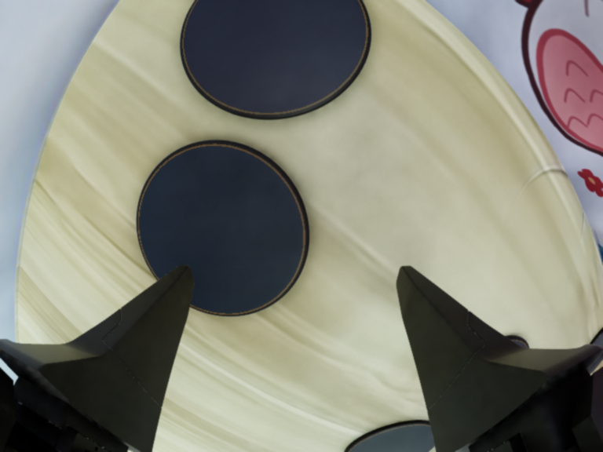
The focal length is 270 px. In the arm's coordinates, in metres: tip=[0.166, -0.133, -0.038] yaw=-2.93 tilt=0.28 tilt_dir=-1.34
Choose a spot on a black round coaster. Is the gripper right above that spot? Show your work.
Black round coaster: pixel (222, 189)
Going straight down, the gripper lands at: (296, 239)
Gap right in the picture ≈ -0.042 m
Gap up in the picture ≈ 0.028 m
Picture right, in the arm's axes = (cos(yaw), sin(yaw)) = (cos(-2.93), sin(-2.93)) = (-0.978, -0.210)
Picture up, in the arm's axes = (-sin(yaw), cos(yaw)) = (0.210, -0.978)
Move = gap right × picture right + gap up × picture up = -0.042 × (-0.978, -0.210) + 0.028 × (0.210, -0.978) = (0.047, -0.019) m
Goal = tip + move = (0.166, -0.133) + (0.047, -0.019) = (0.213, -0.152) m
Distance to move = √(0.047² + (-0.019)²) = 0.051 m
Lined up (within 0.02 m)? 0.051 ≥ 0.02, so no
